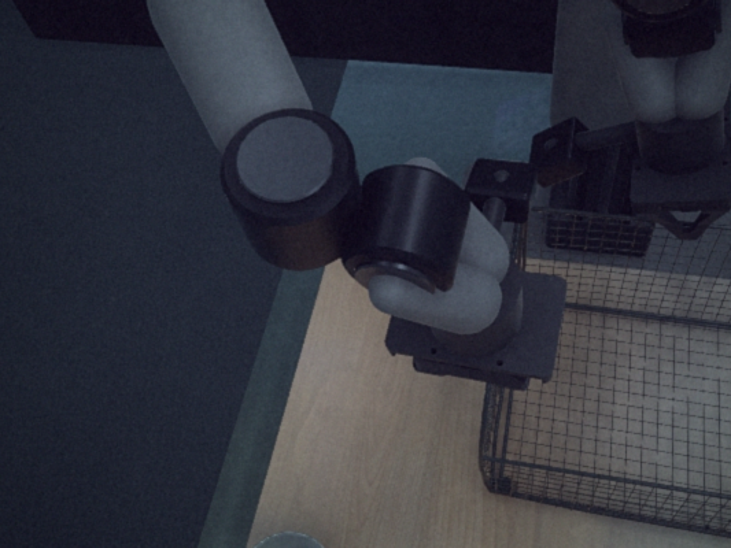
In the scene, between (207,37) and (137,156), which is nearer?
(207,37)

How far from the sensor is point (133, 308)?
1.576m

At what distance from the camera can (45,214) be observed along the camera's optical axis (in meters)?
1.736

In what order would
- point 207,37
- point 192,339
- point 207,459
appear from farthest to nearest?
point 192,339
point 207,459
point 207,37

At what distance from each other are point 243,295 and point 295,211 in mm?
1218

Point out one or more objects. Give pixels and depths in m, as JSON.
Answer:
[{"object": "black wire basket", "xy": [504, 488], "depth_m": 0.704}]

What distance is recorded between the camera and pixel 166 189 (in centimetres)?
172.5

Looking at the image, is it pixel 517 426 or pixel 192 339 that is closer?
pixel 517 426

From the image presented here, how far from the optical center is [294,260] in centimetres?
39.5

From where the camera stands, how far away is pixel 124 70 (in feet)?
6.370

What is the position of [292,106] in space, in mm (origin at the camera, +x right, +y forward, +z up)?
(-36, 393, 83)

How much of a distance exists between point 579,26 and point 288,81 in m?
0.456

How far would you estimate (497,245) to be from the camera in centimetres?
43.0

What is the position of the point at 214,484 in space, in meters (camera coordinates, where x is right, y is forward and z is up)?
(-0.258, 1.366, -0.360)

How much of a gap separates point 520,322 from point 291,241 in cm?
16.6

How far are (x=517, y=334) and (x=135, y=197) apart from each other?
4.574ft

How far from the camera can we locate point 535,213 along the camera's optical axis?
52.71 inches

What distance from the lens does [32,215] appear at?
174.0cm
